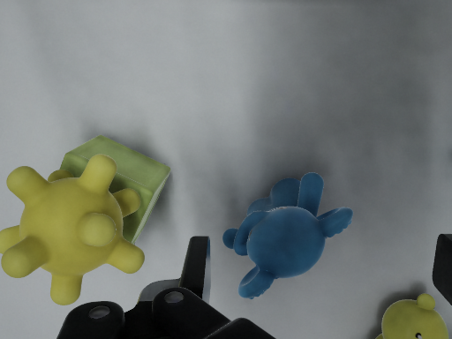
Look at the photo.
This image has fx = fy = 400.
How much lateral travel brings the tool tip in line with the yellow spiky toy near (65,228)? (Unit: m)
0.11 to the left
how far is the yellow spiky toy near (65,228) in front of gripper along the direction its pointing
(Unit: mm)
15
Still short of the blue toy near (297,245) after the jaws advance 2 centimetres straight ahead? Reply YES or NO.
YES.
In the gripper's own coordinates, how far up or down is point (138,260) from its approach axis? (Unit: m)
0.03 down
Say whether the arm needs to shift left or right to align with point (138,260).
left
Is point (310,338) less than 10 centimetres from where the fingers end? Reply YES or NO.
NO.
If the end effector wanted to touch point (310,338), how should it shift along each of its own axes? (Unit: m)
0.03 to the right, 0.14 down, 0.12 forward
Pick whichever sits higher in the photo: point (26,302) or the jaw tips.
The jaw tips.
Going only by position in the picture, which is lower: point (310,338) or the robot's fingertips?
Point (310,338).
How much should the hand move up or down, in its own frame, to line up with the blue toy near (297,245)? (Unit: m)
0.02 down
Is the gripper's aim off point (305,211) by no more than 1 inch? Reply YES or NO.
YES.
